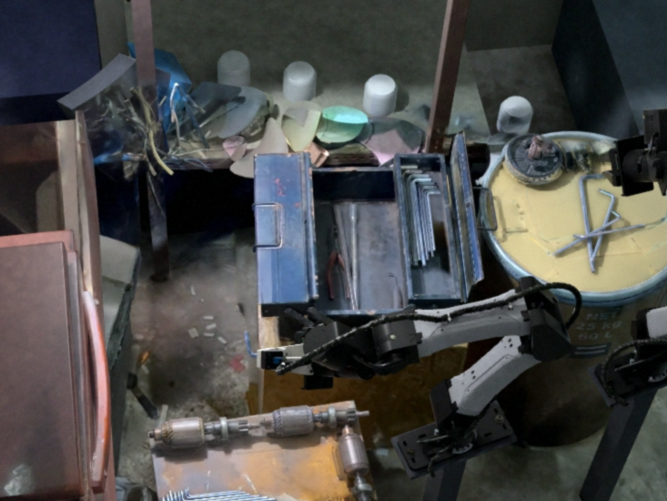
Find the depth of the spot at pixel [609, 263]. 2.86 meters
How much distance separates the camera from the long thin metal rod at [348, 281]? 2.99 meters
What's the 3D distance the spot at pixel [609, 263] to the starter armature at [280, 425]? 0.70 meters
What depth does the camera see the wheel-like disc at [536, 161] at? 2.95 meters
